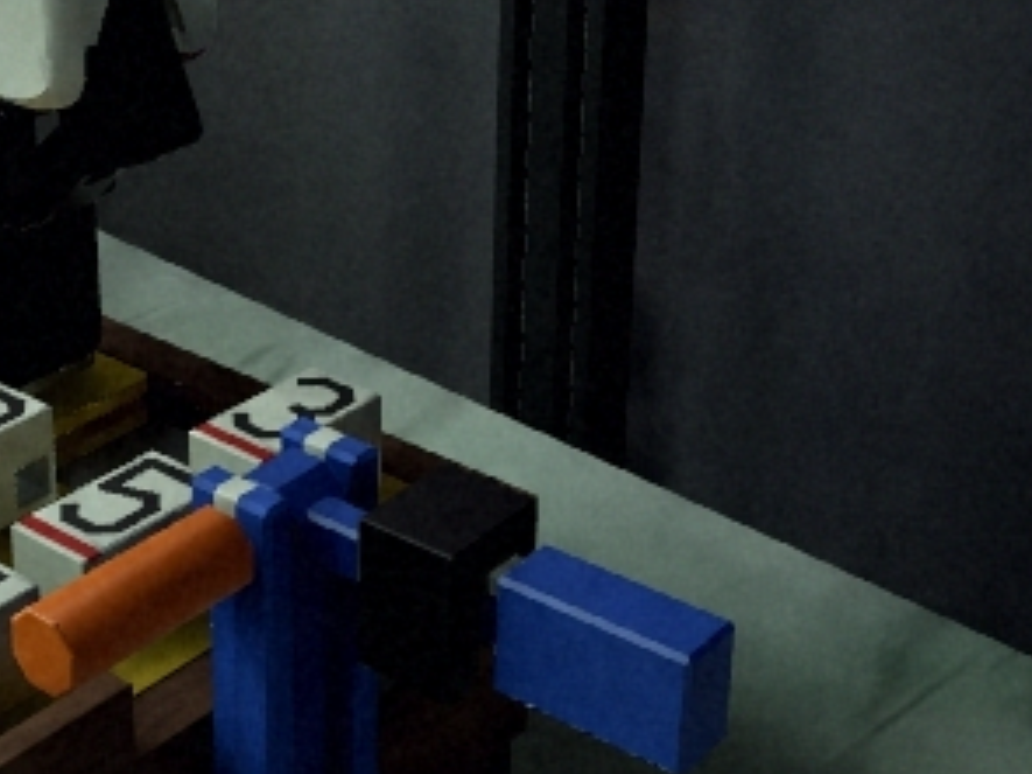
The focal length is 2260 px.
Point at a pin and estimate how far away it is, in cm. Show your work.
Position in the image: (89, 618)
Edge pixels: (21, 667), (244, 532)
Apparent size = √((244 − 21)² + (667 − 532)²) = 261 px
True size ≈ 4.4 cm
Depth = focal length × true size ÷ apparent size = 2260 × 4.4 ÷ 261 = 38.1 cm
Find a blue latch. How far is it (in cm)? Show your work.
Position in the image: (617, 677)
Edge pixels: (479, 604), (727, 708)
Apparent size = √((727 − 479)² + (708 − 604)²) = 269 px
True size ≈ 4.3 cm
Depth = focal length × true size ÷ apparent size = 2260 × 4.3 ÷ 269 = 36.1 cm
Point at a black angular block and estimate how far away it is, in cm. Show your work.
Position in the image: (463, 513)
Edge pixels: (389, 678), (470, 473)
Apparent size = √((470 − 389)² + (678 − 473)²) = 220 px
True size ≈ 3.6 cm
Depth = focal length × true size ÷ apparent size = 2260 × 3.6 ÷ 220 = 37.0 cm
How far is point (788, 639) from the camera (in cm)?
59.1
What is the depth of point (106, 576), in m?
0.365
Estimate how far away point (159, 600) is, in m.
0.365
